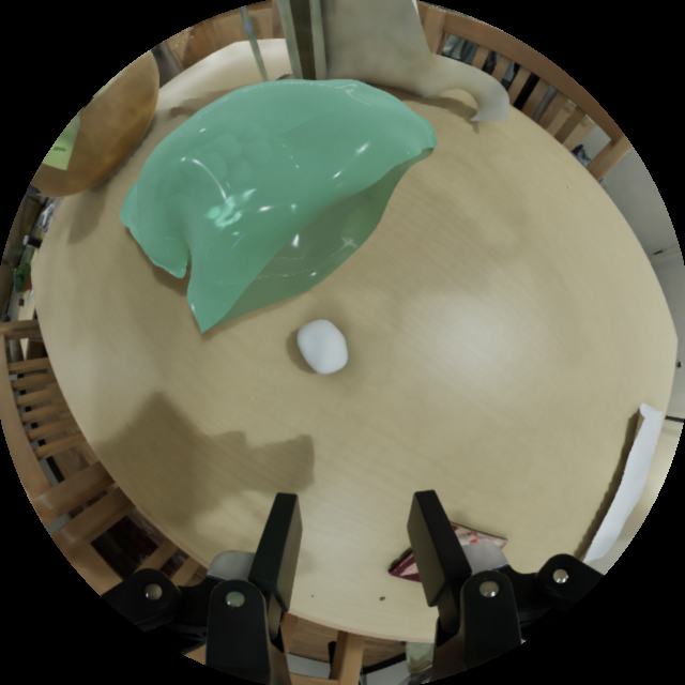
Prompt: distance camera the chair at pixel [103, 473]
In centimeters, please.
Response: The depth is 20.0 cm.

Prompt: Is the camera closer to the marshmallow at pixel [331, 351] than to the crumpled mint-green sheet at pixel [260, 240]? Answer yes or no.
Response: no

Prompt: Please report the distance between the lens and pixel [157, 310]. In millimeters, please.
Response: The depth is 164 mm.

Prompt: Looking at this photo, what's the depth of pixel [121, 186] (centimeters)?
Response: It's roughly 17.7 cm from the lens.

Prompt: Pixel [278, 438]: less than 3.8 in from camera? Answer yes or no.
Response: no

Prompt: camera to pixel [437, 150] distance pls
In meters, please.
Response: I'd say 0.167 m.

